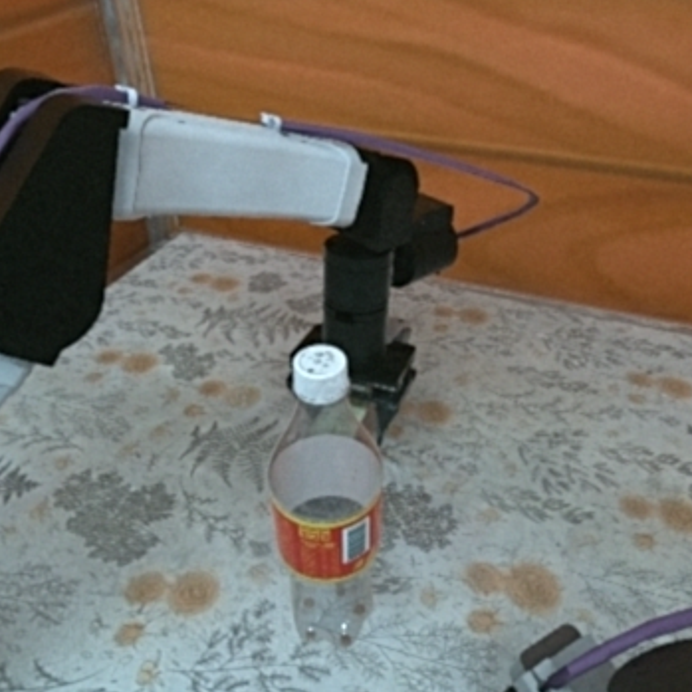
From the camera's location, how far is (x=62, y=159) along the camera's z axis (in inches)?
10.74

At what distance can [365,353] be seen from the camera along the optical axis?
523 mm

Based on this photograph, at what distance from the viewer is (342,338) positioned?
0.515 metres

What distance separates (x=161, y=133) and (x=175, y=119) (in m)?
0.022

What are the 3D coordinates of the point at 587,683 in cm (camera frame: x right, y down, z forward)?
(12.7, 17.6, 31.6)

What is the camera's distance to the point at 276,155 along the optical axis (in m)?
0.373

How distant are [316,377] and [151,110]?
0.167m

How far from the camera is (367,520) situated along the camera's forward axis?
37.1cm

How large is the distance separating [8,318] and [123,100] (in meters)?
0.125

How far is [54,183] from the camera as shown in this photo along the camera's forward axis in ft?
0.903

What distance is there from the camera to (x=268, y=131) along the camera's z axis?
0.378m

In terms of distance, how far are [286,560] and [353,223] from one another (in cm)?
23.3

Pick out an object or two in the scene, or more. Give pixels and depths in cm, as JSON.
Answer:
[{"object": "small white bottle cap", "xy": [326, 367], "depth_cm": 32.3}, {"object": "clear bottle", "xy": [330, 472], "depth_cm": 34.4}]

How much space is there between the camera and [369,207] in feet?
1.432

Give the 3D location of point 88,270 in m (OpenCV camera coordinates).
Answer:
(-0.125, -0.038, 0.304)
